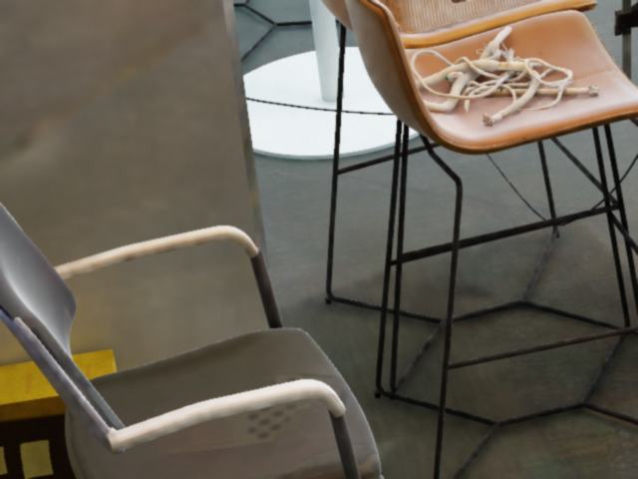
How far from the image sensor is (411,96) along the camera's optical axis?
4.232 meters

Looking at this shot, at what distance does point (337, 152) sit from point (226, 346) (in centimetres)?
95.1

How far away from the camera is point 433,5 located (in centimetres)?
469.3

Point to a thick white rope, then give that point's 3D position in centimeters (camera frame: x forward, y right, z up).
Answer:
(499, 37), at (459.7, 32.9, 36.7)

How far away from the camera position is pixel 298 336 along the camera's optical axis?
14.151 feet

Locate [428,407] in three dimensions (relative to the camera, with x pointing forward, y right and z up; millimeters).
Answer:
(4897, 211, -325)

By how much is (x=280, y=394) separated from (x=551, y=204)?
173.5cm

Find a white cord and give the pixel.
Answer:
(417, 54)

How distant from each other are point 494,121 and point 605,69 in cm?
29.1

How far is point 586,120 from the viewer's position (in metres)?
4.312

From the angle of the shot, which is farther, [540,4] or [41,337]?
[540,4]

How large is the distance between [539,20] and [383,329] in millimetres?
683

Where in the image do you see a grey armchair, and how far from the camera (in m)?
(213, 405), 3.770 m

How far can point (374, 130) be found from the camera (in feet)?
19.566

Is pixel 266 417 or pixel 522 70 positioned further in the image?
pixel 522 70

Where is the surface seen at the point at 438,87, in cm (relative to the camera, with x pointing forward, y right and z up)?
(454.9, 21.4, 27.4)

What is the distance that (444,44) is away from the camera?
4.667 metres

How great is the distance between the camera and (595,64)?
4552mm

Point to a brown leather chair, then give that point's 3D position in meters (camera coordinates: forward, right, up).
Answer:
(614,103), at (4.352, 0.509, 0.234)

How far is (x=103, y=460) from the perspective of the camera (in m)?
4.041

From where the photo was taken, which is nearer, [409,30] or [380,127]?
[409,30]
